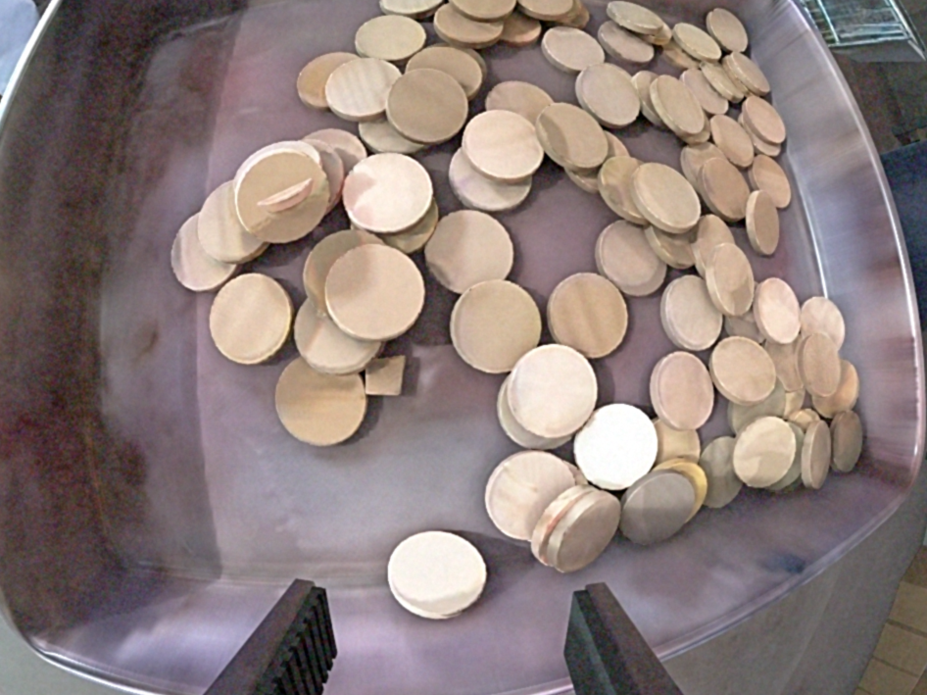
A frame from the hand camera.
gripper to the wooden disc at (415, 571): go left or go right? Reply in plain English.
Answer:
I'm going with left.
how far point (542, 192) from gripper fingers
Reply in plain English.
Answer:
16.0 centimeters in a straight line.
In the direction the gripper is pointing, how far off is the wooden disc at (415, 571)? Reply in plain English.
Answer:
The wooden disc at (415, 571) is 5.2 centimeters ahead.
How deep is point (355, 534) relative to the fingertips, in the gripper's pointing direction? Reply in plain English.
Answer:
6.7 centimeters along the approach axis.
Give me the in-plane correction for aiming the gripper at point (589, 169). Reply in plain English.
Answer:
That's 5.7 centimeters to the right and 13.1 centimeters up.
Point (355, 534) - right of the hand or not? (yes/no)
Answer:
no
How much reach is still needed along the approach axis to get level with point (589, 169)? Reply in plain English.
Answer:
About 9.1 centimeters.
